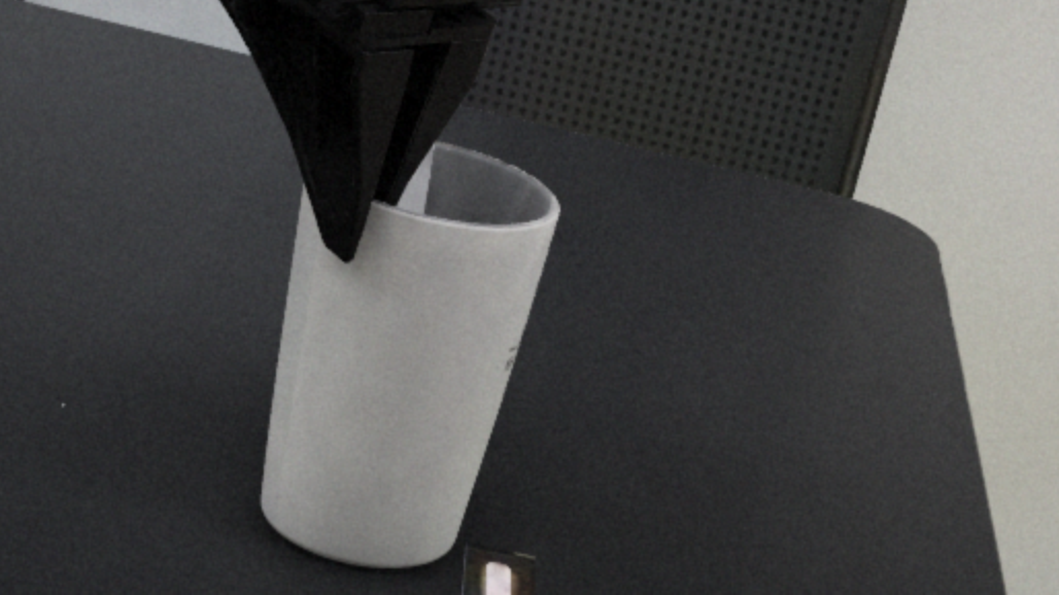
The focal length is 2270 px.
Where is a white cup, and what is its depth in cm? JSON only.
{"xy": [345, 449], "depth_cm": 74.0}
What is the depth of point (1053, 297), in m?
1.668
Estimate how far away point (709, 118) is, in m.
1.663
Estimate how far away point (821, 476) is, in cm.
90.7
